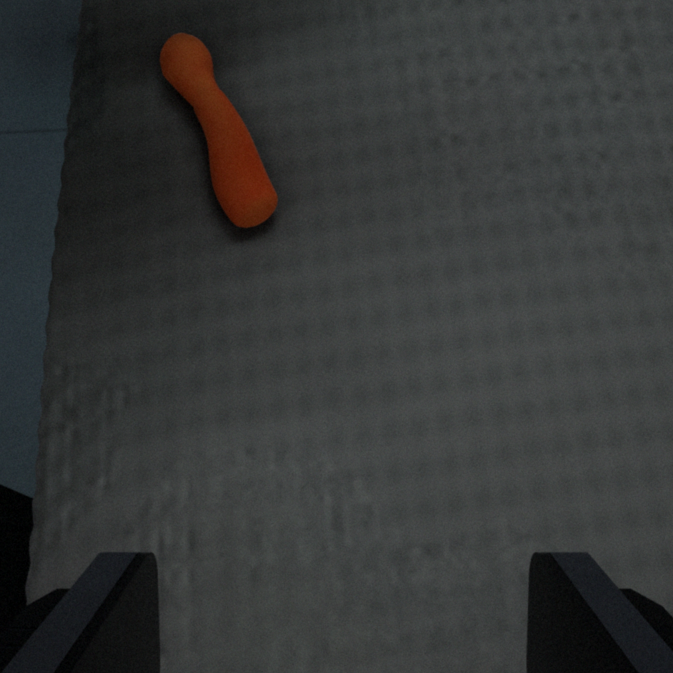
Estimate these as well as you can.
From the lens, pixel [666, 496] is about 0.209 m away.
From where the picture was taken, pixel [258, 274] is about 0.232 m away.
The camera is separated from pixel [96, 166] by 0.246 m.
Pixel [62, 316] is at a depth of 0.227 m.
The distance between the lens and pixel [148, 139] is 0.249 m.
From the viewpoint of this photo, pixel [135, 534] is 0.205 m away.
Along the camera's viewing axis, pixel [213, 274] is 0.232 m out.
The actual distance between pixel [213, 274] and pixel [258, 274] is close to 0.014 m.
